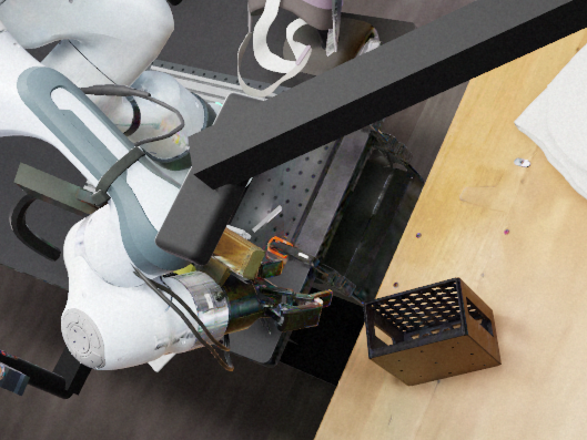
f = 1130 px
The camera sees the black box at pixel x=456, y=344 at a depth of 1.41 m.
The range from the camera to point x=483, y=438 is 1.46 m.
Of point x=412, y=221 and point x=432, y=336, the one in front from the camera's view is point x=432, y=336.
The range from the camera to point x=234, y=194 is 0.75 m.
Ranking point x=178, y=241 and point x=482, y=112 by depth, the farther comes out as point x=482, y=112.
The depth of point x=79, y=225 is 1.25 m.
